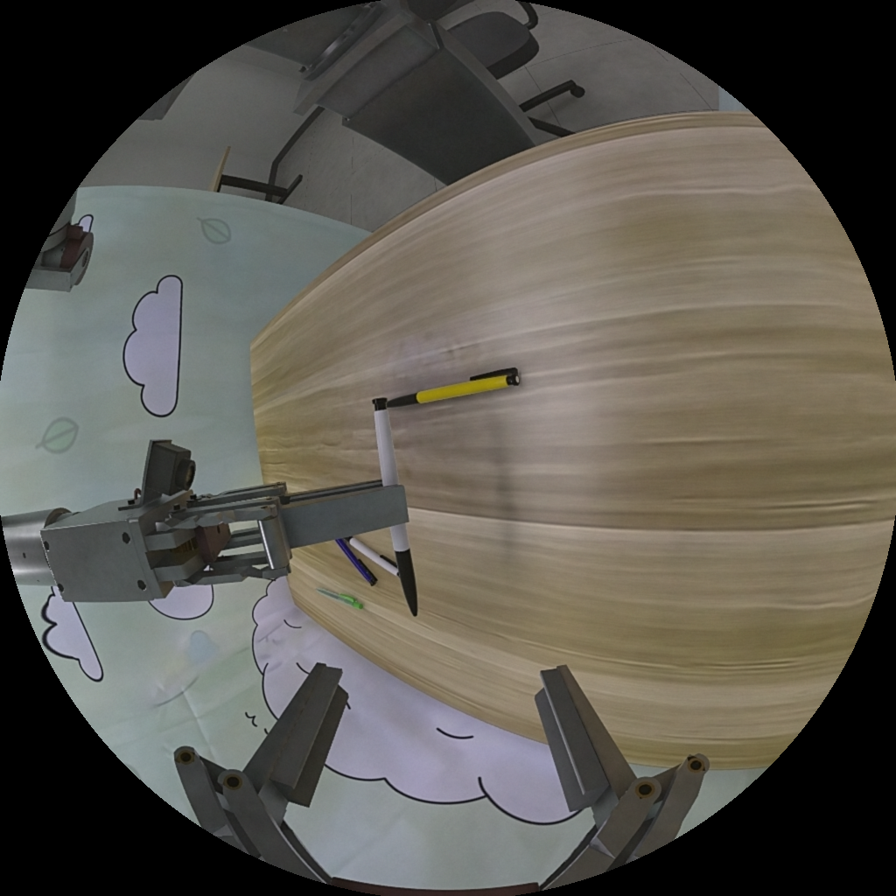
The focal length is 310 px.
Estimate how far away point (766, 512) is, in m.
0.116
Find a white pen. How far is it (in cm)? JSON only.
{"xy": [384, 440], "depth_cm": 17.0}
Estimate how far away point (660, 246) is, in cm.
13.3
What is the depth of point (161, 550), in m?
0.101
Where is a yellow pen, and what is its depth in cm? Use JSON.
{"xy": [493, 383], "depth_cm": 21.5}
